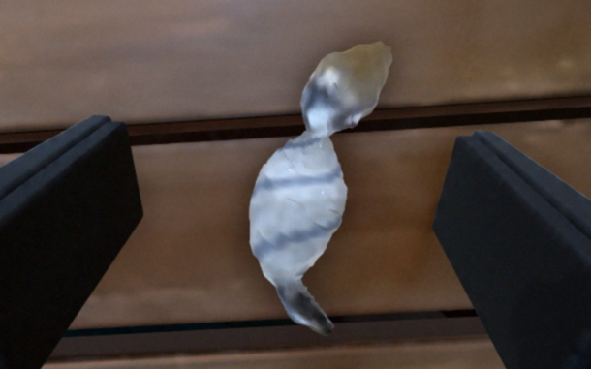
Point (344, 88) and point (515, 212): which is further from the camera?
point (344, 88)
Point (476, 168) and point (304, 319): which is further from the camera?
point (304, 319)
Point (121, 184) and point (319, 325): which is further from the camera?
point (319, 325)
